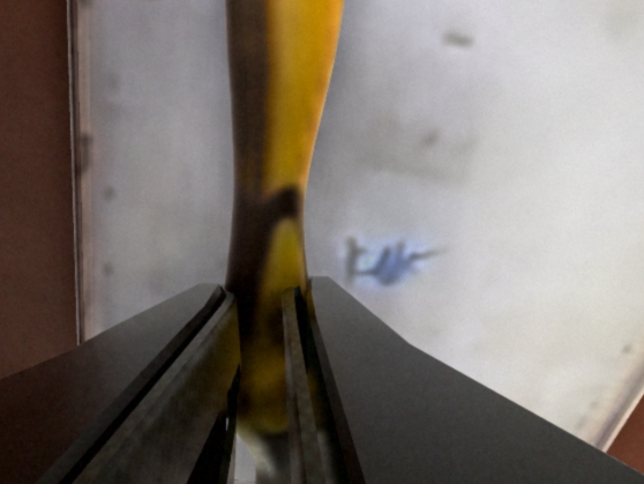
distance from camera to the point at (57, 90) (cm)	9.2
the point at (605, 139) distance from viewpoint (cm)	9.4
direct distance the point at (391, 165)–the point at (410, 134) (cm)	0.6
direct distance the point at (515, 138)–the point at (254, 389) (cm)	5.4
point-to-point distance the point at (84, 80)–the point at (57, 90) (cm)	0.8
